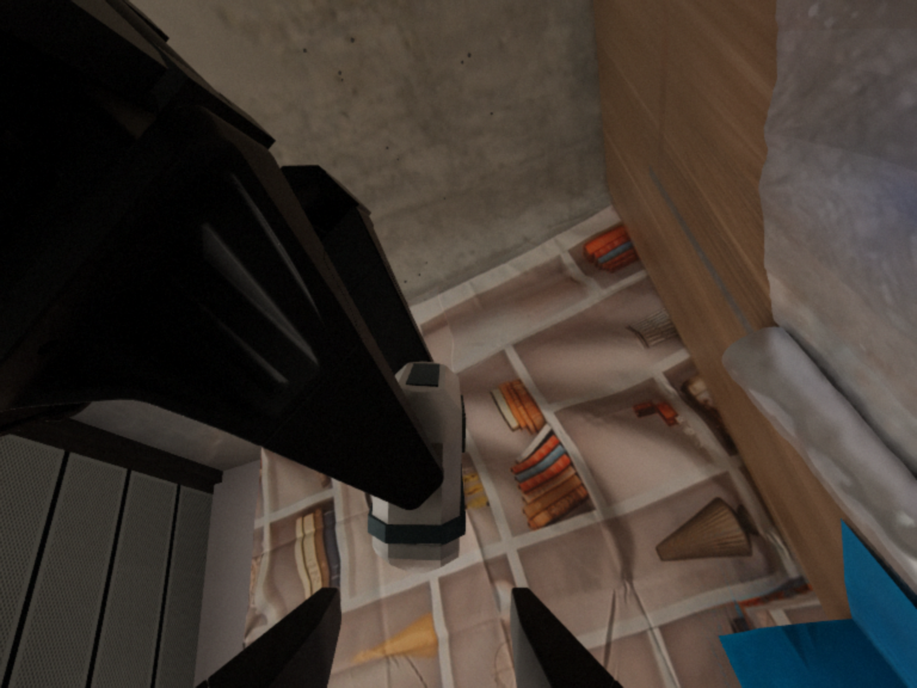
tip-to-spot at pixel <813, 161> offset	Right: 23 cm, up: 11 cm and forward: 23 cm
offset from gripper axis to the spot at pixel <792, 41>	Right: 20 cm and up: 18 cm
fingers to the spot at pixel <836, 438> forward along the gripper's pointing direction	25 cm
